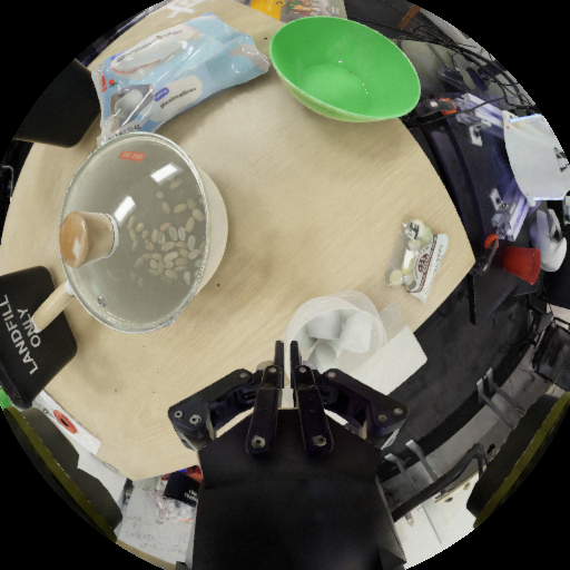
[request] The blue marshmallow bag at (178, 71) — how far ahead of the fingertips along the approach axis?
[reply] Roughly 0.7cm.
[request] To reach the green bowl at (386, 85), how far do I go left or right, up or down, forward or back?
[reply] Right by 11.8cm; up by 28.6cm; forward by 5.6cm.
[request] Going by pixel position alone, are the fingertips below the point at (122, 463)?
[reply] No.
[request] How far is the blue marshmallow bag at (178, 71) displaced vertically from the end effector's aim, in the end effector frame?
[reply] Up by 26.5cm.
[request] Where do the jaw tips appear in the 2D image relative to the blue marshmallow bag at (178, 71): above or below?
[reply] Below.
